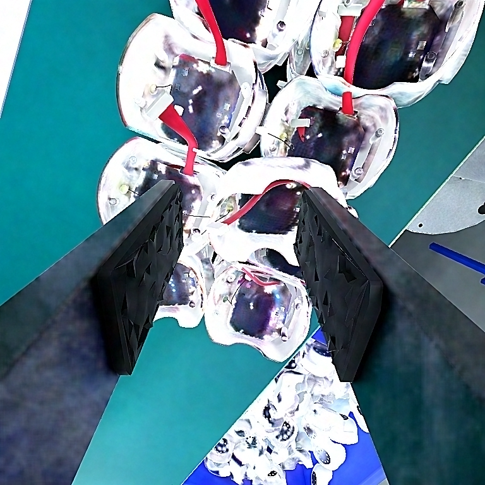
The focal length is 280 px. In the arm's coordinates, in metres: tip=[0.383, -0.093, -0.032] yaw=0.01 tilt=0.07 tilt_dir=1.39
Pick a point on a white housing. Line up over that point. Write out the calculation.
White housing: at (240, 289)
Going straight down, the gripper lands at: (239, 183)
Error right in the image ≈ 0.007 m
Error up in the image ≈ -0.106 m
Image right, in the arm's axes = (cos(yaw), sin(yaw)) = (cos(0.01), sin(0.01)) = (1.000, 0.010)
Image up, in the arm's axes = (-sin(yaw), cos(yaw)) = (-0.010, 1.000)
Move = error right × image right + error up × image up = 0.007 × (1.000, 0.010) + (-0.106) × (-0.010, 1.000) = (0.008, -0.106) m
Target = tip + move = (0.383, -0.093) + (0.008, -0.106) = (0.391, -0.199) m
Distance to move = √(0.008² + (-0.106)²) = 0.106 m
Already lined up (within 0.02 m)? 0.106 ≥ 0.02, so no
